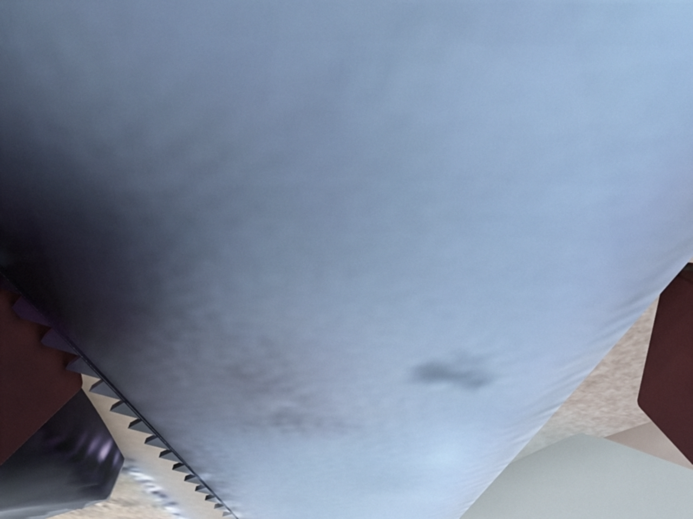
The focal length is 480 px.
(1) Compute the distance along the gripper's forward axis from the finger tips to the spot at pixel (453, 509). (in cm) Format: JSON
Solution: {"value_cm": 2.3}
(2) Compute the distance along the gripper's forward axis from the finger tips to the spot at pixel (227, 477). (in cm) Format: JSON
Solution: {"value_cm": 1.9}
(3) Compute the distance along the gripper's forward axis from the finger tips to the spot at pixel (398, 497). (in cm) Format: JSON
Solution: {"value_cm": 2.1}
